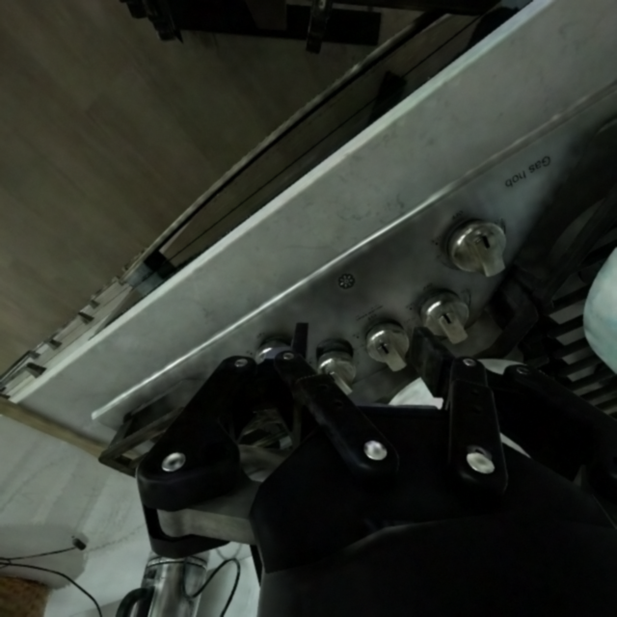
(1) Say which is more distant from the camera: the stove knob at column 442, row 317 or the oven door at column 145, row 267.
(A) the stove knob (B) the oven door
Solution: (B)
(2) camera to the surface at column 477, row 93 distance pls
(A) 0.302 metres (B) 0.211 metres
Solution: (B)
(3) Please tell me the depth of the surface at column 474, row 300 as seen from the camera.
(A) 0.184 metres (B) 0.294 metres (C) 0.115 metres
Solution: (B)
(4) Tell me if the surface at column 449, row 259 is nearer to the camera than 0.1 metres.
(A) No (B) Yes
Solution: (A)
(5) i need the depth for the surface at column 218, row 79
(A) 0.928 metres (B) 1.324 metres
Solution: (A)
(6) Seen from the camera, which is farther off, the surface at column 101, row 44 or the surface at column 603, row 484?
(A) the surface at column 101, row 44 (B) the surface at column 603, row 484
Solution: (A)
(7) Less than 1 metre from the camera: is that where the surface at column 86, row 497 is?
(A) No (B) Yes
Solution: (B)
